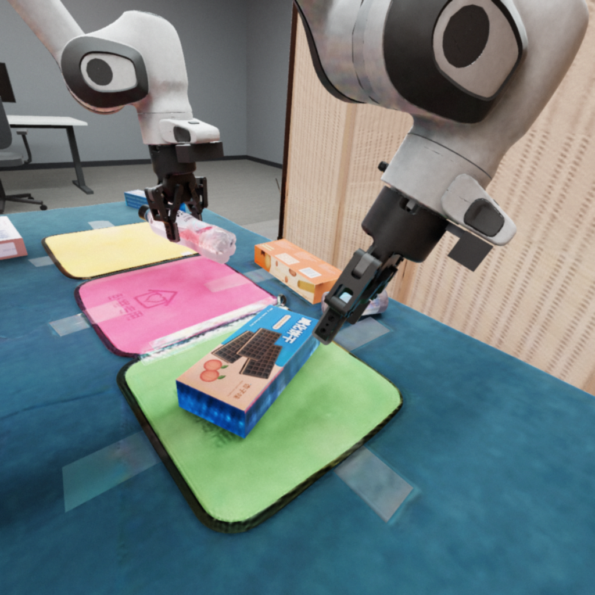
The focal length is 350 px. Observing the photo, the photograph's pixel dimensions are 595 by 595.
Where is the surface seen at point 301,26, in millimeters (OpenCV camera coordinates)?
(18, -1142, 1484)

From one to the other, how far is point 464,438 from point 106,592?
385mm

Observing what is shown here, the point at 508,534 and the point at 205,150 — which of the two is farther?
the point at 205,150

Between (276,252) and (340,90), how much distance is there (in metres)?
0.47

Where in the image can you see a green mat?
(222,479)

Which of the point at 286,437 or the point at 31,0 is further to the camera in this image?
the point at 31,0

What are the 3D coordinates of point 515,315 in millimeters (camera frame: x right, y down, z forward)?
(589, 50, 954)

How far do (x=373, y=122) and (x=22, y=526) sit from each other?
128.6 centimetres

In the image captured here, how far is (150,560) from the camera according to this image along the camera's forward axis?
29.2 cm

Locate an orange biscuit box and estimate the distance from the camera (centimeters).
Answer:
[307, 271], 71.1 centimeters

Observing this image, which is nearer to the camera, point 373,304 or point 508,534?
point 508,534

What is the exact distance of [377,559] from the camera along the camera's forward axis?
0.30 m

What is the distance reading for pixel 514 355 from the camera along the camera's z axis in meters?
0.99

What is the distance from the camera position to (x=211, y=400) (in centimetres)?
39.5

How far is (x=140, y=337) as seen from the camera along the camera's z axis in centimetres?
55.0

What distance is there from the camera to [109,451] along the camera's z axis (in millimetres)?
377

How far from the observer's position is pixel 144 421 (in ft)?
1.34

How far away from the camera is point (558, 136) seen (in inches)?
30.38

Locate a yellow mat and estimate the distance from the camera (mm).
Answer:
(76, 248), 828 mm

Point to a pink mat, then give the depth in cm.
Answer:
[160,314], 60.9 cm

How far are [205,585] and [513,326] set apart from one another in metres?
0.97
